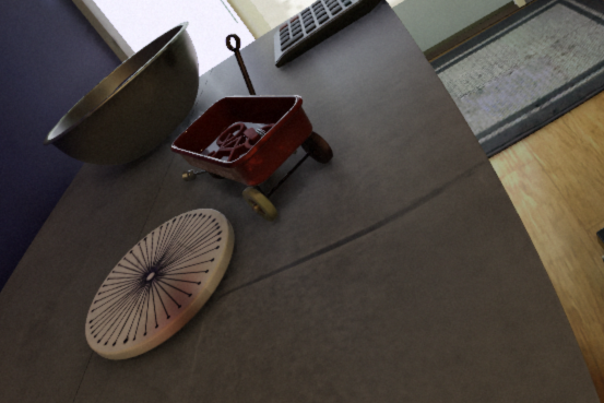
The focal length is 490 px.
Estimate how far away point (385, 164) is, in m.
0.222
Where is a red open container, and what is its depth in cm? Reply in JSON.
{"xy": [299, 127], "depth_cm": 22.8}
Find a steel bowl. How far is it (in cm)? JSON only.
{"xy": [102, 118], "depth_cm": 42.4}
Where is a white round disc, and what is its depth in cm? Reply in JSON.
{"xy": [172, 268], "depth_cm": 25.6}
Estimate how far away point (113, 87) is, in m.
0.590
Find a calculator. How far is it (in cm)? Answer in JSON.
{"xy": [300, 38], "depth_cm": 41.9}
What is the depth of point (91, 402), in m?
0.217
